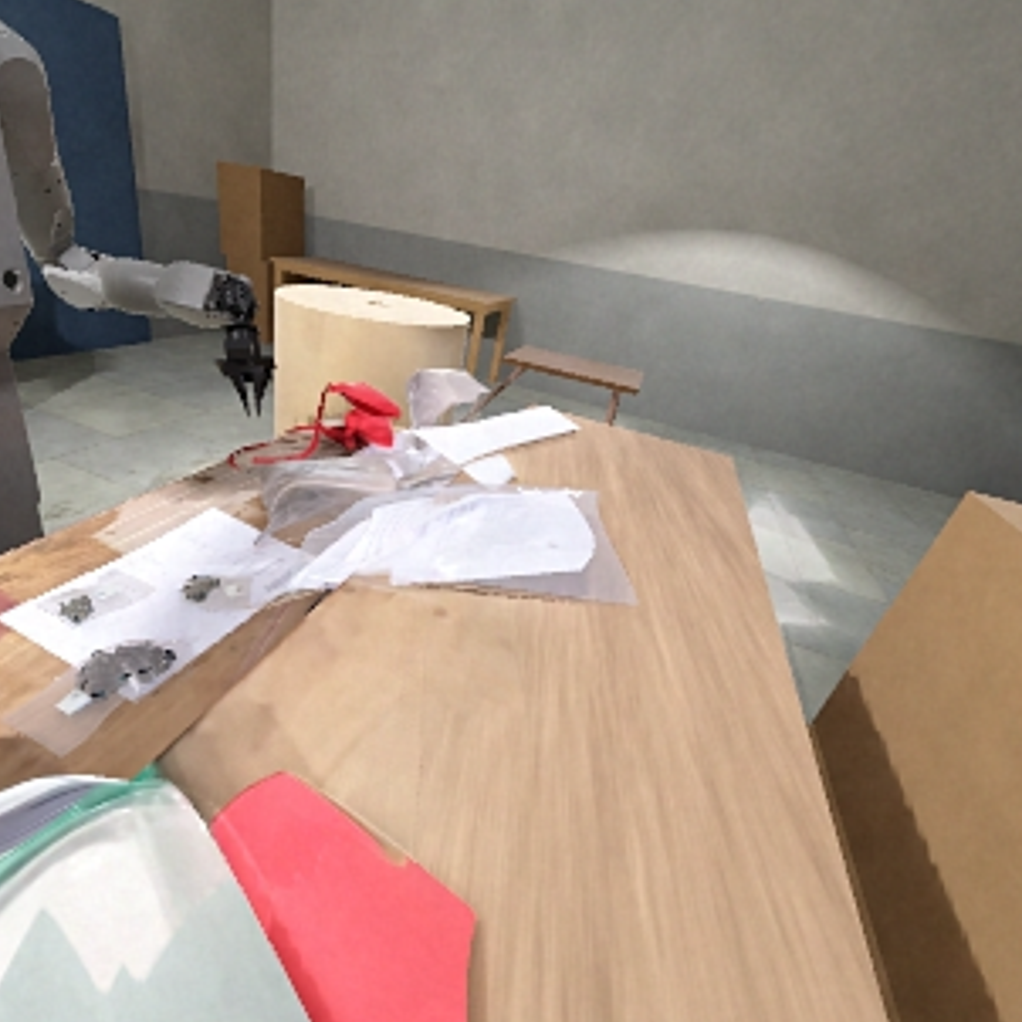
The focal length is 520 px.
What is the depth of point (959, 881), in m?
0.420
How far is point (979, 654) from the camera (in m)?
0.473
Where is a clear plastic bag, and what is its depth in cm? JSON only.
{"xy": [499, 529], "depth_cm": 57.3}
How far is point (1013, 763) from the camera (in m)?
0.407
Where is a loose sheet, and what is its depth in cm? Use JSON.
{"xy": [519, 431], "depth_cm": 91.6}
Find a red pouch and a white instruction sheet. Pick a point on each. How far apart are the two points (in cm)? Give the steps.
Red pouch: pixel (370, 1013), depth ≈ 21.8 cm
White instruction sheet: pixel (201, 536), depth ≈ 76.3 cm
Difference in the image plane ≈ 36.5 cm
Depth difference = 76.3 - 21.8 = 54.5 cm
Total distance = √(difference in the image plane² + depth difference²) = √(36.5² + 54.5²) = 65.6 cm
